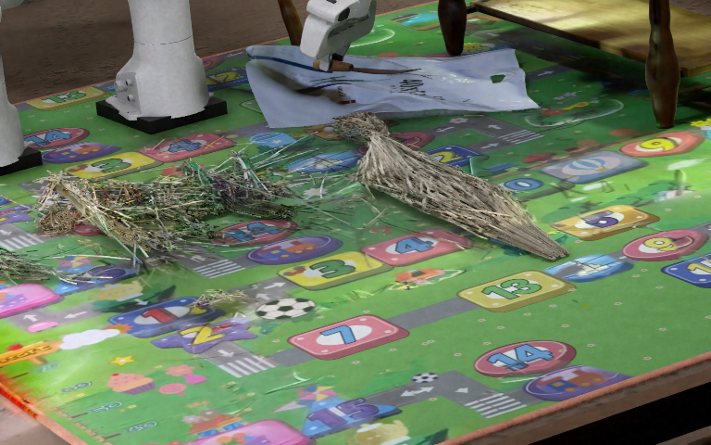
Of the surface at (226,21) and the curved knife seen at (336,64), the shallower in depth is the curved knife seen at (336,64).
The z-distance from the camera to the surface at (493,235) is 4.21 metres.
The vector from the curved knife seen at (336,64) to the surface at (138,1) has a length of 0.40 metres.
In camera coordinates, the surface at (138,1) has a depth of 4.91 metres.
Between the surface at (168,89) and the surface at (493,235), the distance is 0.98 metres.
